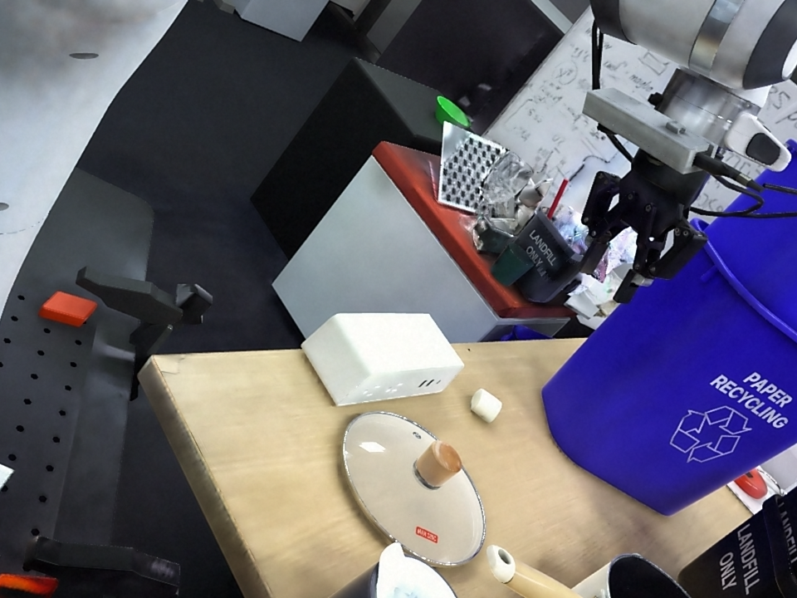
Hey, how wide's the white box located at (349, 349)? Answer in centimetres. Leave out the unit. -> 9.1
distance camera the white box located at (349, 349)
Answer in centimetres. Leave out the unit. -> 77.1
